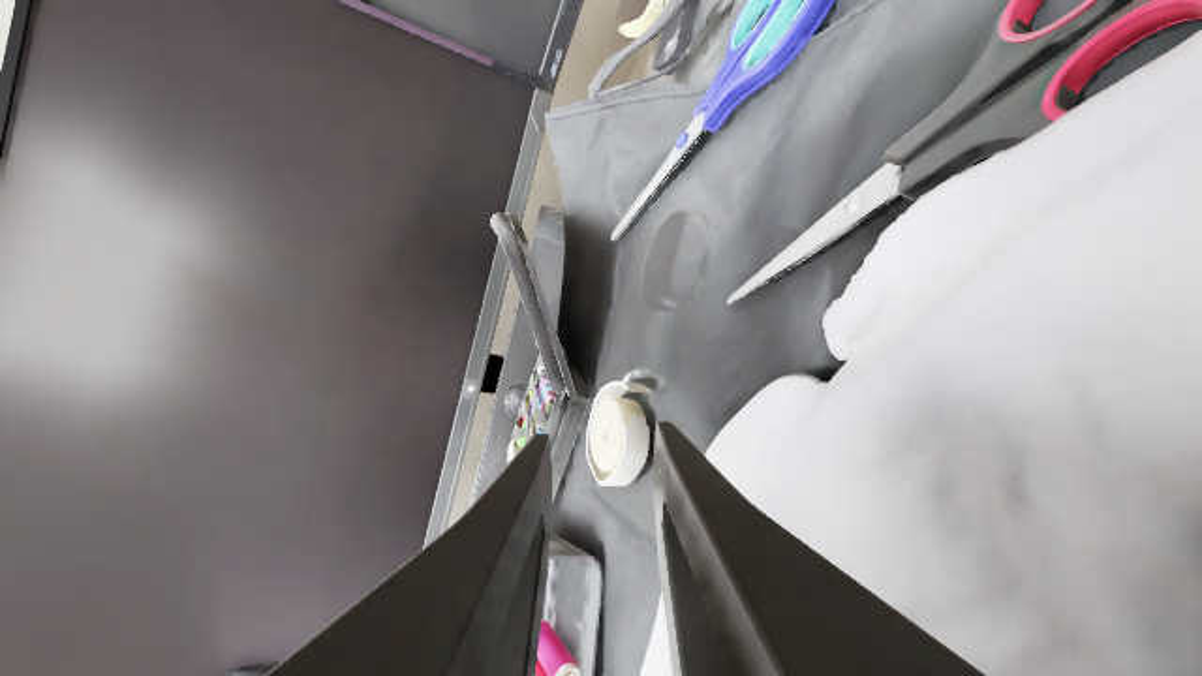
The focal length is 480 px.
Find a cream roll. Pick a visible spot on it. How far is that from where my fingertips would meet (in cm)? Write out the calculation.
Where the fingertips would meet: at (601, 452), depth ≈ 9.6 cm
Cream roll: at (616, 421), depth ≈ 28.7 cm
Ahead = object depth - fingertip depth = 28.7 - 9.6 = 19.1 cm
Right of the fingertips ≈ 0.9 cm
Down from the fingertips ≈ 2.7 cm
Distance = √(ahead² + right² + down²) = √(19.1² + 0.9² + 2.7²) = 19.3 cm
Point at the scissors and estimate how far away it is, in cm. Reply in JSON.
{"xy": [996, 117], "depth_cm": 14.6}
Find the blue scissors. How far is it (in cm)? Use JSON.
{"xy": [748, 68], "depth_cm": 27.4}
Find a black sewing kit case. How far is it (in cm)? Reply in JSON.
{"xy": [570, 395], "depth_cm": 35.6}
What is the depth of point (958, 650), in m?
0.11
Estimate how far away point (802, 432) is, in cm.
17.6
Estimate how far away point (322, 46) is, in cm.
42.0
